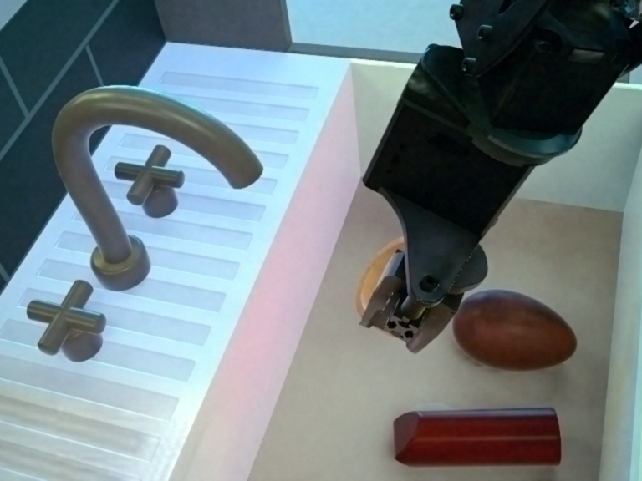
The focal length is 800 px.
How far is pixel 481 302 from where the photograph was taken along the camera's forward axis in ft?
1.32

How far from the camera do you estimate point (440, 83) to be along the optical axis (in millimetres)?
249

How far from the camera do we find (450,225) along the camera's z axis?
0.911 feet

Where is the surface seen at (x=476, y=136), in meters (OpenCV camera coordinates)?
(0.048, -0.032, 0.248)

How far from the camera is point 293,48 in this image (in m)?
0.47

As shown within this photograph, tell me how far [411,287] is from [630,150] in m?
0.24

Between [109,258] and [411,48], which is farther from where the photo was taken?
[411,48]

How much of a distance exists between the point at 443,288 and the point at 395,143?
0.164ft

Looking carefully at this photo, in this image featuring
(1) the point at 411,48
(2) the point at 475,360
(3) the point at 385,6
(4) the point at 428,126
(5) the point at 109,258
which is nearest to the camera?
(4) the point at 428,126

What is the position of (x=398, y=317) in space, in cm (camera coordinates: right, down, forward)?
(2.6, 2.6, 27.0)

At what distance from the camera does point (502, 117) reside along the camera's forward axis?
238 millimetres

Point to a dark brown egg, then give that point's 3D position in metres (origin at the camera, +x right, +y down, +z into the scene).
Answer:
(514, 341), at (0.093, 0.049, 0.391)

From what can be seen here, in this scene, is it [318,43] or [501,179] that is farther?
[318,43]

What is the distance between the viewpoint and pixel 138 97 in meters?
0.27

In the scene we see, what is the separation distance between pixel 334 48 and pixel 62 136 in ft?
0.69

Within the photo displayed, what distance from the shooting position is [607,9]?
232 millimetres

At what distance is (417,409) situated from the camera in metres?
0.41

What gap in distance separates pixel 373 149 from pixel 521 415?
7.69 inches
